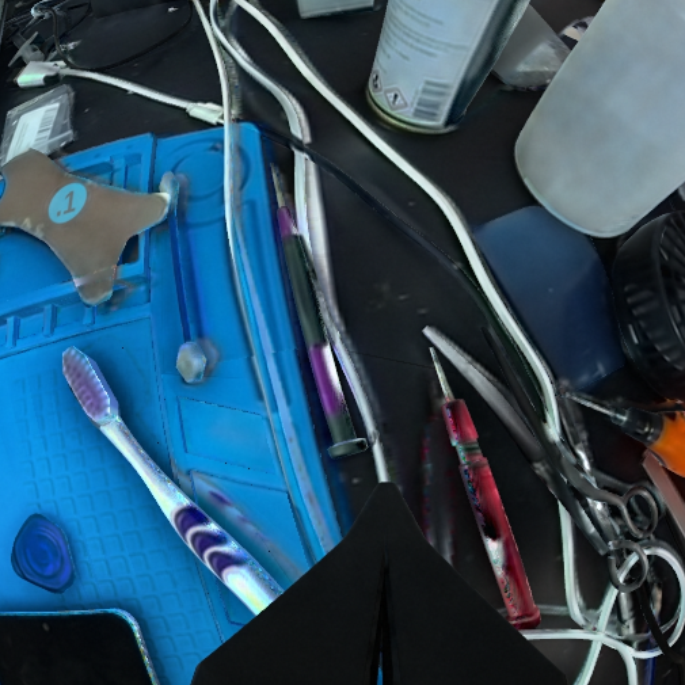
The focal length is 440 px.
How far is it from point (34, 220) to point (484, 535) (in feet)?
0.697

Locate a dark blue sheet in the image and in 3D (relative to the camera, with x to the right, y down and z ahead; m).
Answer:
(567, 339), at (0.094, -0.002, 0.166)

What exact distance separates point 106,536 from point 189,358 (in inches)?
2.76

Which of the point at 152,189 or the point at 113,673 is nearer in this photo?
the point at 113,673

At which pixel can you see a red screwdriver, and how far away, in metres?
[520, 604], 0.129 metres

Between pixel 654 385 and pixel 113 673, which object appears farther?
pixel 654 385

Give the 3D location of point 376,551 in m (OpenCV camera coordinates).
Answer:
(0.005, 0.036, 0.069)

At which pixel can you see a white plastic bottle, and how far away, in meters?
(617,151), 0.134 meters

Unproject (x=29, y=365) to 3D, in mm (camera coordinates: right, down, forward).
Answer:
(-122, 6, 140)

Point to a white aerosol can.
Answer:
[432, 56]

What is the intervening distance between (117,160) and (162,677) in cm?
20.3

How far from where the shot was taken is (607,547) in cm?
13.7

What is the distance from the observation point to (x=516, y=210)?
0.181 meters

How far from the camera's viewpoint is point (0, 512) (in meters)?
0.124

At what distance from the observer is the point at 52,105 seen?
17.3 centimetres

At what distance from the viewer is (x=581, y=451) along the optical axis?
152 millimetres

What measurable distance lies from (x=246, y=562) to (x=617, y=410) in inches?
5.75

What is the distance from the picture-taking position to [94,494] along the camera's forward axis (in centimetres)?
13.1

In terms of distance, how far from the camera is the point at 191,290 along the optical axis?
15.3cm

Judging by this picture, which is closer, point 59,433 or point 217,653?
point 217,653

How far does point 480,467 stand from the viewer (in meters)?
0.142
